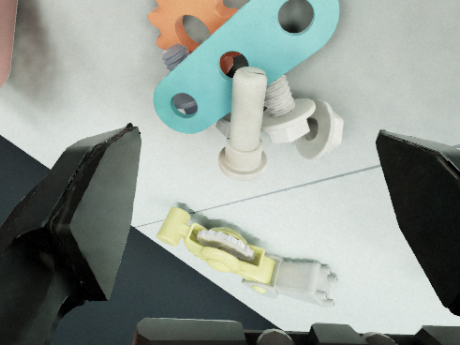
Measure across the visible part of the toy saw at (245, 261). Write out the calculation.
Real size ≈ 18.3 cm
Edge pixels: (160, 228), (328, 294)
Apparent size = √((328 - 160)² + (294 - 228)²) = 180 px
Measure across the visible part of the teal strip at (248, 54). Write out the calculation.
Real size ≈ 3.5 cm
Edge pixels: (222, 25), (272, 81)
Apparent size = √((272 - 222)² + (81 - 25)²) = 75 px
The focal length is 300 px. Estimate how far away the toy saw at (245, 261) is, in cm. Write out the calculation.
Depth = focal length · real size / apparent size = 300 · 18.3 / 180 = 30.5 cm
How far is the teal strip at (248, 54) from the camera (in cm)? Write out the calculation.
Depth = focal length · real size / apparent size = 300 · 3.5 / 75 = 14.0 cm
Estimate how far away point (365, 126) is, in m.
0.168
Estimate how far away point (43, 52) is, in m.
0.247
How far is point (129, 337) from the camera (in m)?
0.493
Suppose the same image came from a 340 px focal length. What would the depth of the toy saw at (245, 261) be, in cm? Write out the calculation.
Depth = focal length · real size / apparent size = 340 · 18.3 / 180 = 34.6 cm
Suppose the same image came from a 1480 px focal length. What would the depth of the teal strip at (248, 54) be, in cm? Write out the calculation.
Depth = focal length · real size / apparent size = 1480 · 3.5 / 75 = 69.1 cm
